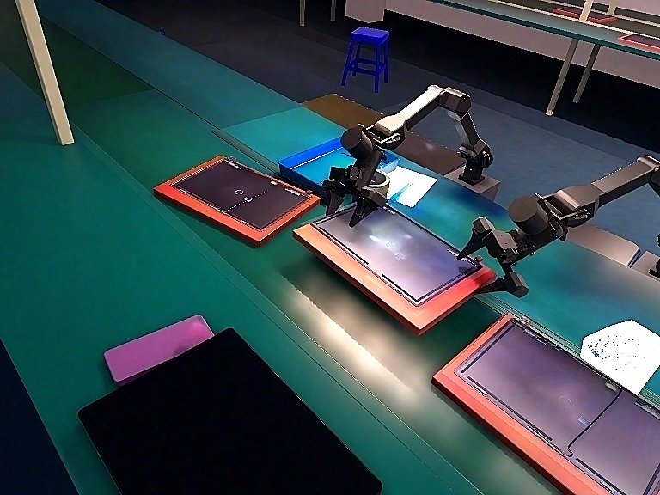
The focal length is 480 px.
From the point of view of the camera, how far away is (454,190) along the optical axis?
5.051ft

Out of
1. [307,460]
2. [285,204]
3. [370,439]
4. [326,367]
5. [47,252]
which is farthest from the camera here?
[285,204]

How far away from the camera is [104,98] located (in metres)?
1.943

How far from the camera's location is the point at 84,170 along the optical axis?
4.878ft

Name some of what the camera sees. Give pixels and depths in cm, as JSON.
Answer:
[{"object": "orange-pink rectangular slab", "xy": [208, 212], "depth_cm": 132.2}, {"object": "flat rectangular panel", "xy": [522, 394], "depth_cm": 91.4}, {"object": "white paper sheet", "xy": [411, 188], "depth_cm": 152.8}]

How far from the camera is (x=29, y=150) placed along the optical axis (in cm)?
156.1

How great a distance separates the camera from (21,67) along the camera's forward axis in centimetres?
215.5

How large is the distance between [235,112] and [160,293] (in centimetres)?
104.6

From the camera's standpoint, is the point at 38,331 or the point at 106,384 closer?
the point at 106,384

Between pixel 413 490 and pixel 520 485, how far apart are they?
18.1cm

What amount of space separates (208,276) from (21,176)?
2.465 feet

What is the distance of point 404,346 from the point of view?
3.332 feet

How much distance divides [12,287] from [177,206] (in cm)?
45.4

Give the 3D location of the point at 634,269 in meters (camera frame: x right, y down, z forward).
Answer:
(0.809, 0.058, 1.278)

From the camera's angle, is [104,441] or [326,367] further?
[326,367]

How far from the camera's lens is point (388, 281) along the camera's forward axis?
3.423 feet

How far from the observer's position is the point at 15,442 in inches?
61.16

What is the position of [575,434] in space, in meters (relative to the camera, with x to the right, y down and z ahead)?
(0.435, 0.332, 0.853)
